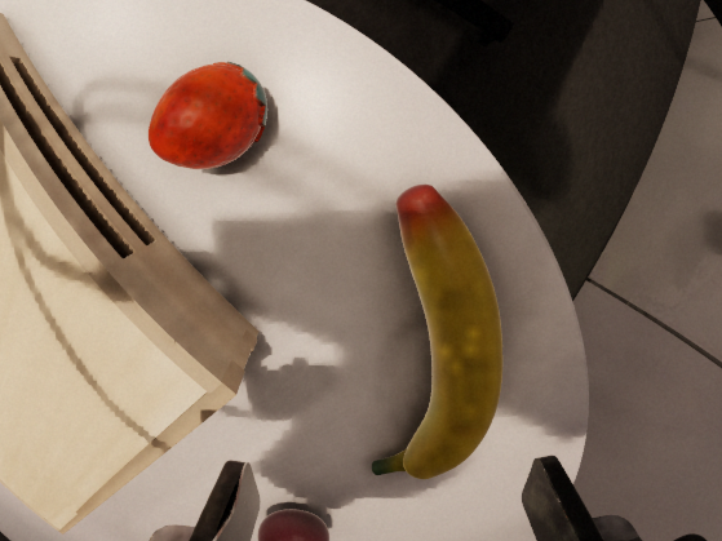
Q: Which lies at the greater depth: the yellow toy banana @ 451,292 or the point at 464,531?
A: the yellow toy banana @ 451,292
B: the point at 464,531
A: B: the point at 464,531
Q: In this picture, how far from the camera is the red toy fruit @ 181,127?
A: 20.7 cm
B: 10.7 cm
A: B: 10.7 cm
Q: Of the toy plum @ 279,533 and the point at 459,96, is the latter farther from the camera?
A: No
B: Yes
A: B: Yes
